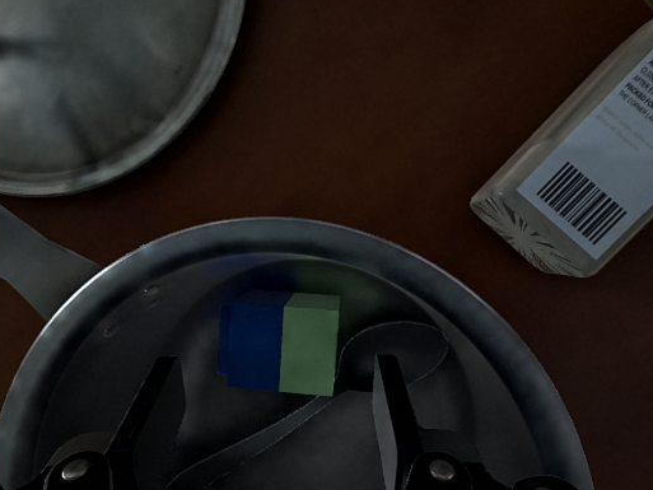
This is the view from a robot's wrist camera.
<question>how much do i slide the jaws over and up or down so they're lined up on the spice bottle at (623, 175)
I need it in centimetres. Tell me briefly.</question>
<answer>You'd go 10.7 cm right and 5.8 cm up.</answer>
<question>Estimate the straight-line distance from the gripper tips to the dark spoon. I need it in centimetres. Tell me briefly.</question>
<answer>I'd put it at 6.4 cm.</answer>
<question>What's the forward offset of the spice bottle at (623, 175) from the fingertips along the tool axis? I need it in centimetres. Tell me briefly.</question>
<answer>Still 2.0 cm.</answer>
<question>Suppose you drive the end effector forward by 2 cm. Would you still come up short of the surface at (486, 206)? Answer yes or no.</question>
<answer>yes</answer>
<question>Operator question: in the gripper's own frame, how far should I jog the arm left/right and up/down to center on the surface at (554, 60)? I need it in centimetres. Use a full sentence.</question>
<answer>It's 11.0 cm right and 9.1 cm up in the gripper's frame.</answer>
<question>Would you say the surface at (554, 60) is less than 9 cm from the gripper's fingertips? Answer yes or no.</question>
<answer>no</answer>
